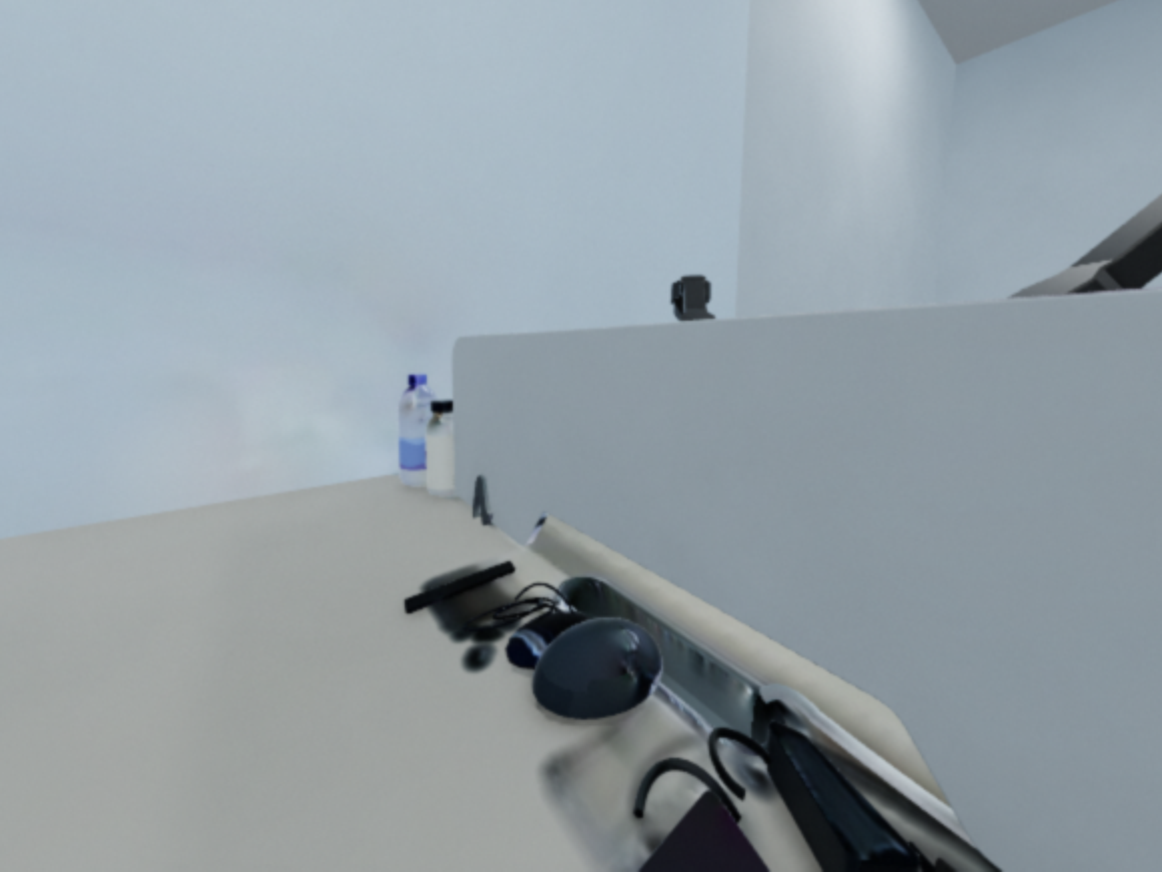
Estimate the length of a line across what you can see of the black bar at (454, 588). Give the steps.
Real span ≈ 11.3 cm
Opposite edges: (404, 607), (514, 566)
Span in pixels = √((514 - 404)² + (607 - 566)²) = 117 px
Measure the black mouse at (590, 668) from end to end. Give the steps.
Real span ≈ 9.0 cm
Opposite edges: (535, 668), (663, 668)
Span in pixels = 663 - 535 = 128 px
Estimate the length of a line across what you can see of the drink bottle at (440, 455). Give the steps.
Real span ≈ 13.5 cm
Opposite edges: (438, 412), (442, 497)
Span in pixels = √((442 - 438)² + (497 - 412)²) = 85 px
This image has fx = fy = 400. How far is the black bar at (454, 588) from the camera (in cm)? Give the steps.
Distance = focal length × real span / span in pixels = 400 × 11.3 / 117 = 38.6 cm
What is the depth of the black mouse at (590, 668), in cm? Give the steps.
Distance = focal length × real span / span in pixels = 400 × 9.0 / 128 = 28.1 cm
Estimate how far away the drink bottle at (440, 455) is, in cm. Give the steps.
Distance = focal length × real span / span in pixels = 400 × 13.5 / 85 = 63.5 cm
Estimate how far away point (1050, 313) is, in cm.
15.0
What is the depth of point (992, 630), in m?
0.167
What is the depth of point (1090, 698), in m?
0.148
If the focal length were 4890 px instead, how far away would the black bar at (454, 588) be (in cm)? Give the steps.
Distance = focal length × real span / span in pixels = 4890 × 11.3 / 117 = 472.3 cm
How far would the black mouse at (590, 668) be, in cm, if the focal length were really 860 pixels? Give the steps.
Distance = focal length × real span / span in pixels = 860 × 9.0 / 128 = 60.5 cm
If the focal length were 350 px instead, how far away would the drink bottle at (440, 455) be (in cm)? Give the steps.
Distance = focal length × real span / span in pixels = 350 × 13.5 / 85 = 55.6 cm
